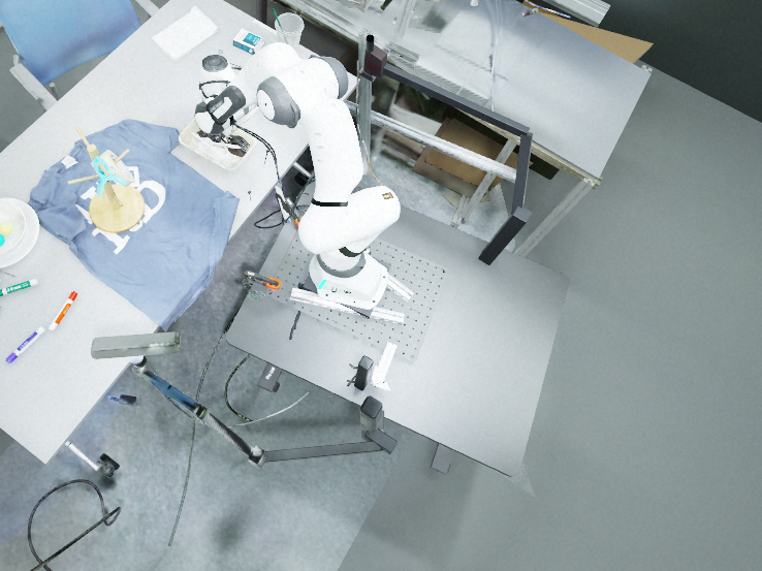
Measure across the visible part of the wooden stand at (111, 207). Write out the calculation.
True size ≈ 16.5 cm
Edges: (91, 202), (143, 215)
Apparent size = √((143 − 91)² + (215 − 202)²) = 54 px
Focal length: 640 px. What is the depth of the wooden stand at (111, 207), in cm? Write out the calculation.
Depth = focal length × true size / apparent size = 640 × 16.5 / 54 = 195.6 cm
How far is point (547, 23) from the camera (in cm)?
249.6
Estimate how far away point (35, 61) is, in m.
2.322
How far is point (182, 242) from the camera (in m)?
1.911
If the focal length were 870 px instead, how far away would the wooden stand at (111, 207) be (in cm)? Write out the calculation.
Depth = focal length × true size / apparent size = 870 × 16.5 / 54 = 265.8 cm
